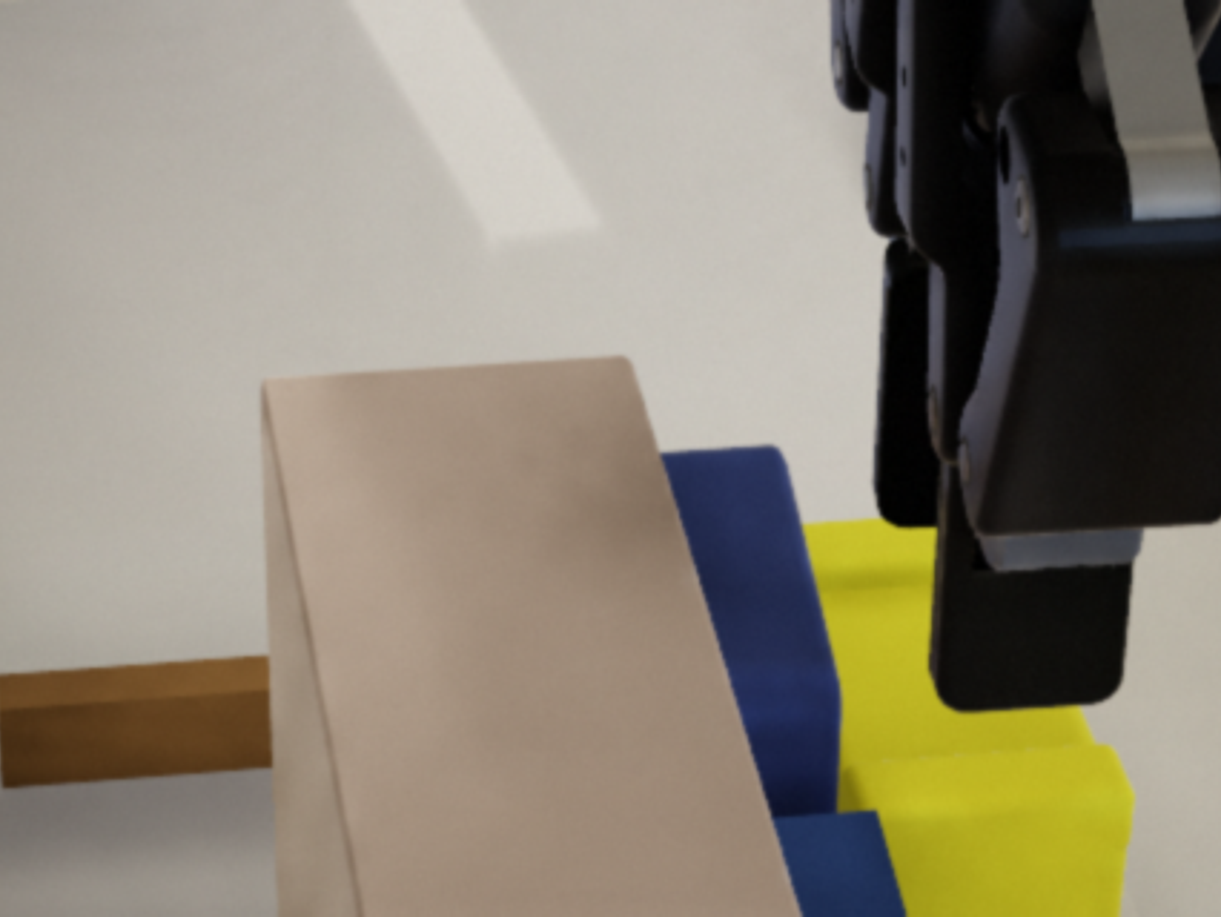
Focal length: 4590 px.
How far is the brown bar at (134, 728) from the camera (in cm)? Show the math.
True size ≈ 1.5 cm
Opposite edges: (130, 664), (138, 779)
Apparent size = √((138 − 130)² + (779 − 664)²) = 115 px
Depth = focal length × true size ÷ apparent size = 4590 × 1.5 ÷ 115 = 59.9 cm
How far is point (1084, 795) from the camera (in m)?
0.56
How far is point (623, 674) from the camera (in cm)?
49.9
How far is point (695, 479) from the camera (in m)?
0.57
